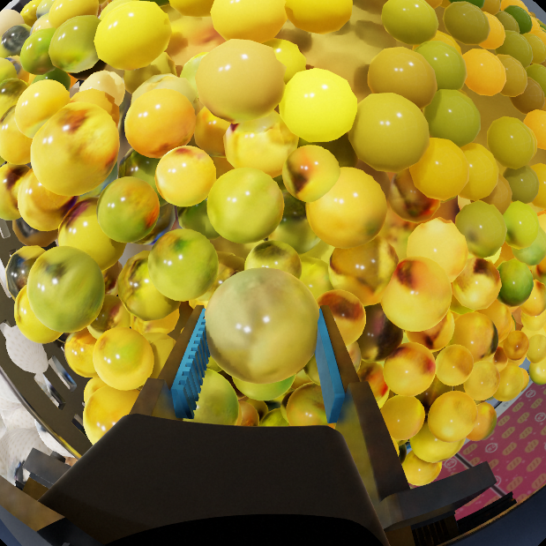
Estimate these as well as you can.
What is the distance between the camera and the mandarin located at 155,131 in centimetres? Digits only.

12.0

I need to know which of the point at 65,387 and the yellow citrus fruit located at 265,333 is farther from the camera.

point at 65,387

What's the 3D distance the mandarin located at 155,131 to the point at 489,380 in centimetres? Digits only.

30.5

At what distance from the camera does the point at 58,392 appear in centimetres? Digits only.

15.8

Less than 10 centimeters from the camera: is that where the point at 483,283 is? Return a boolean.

False

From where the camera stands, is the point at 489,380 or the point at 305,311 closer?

point at 305,311

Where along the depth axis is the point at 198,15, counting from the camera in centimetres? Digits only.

12.3

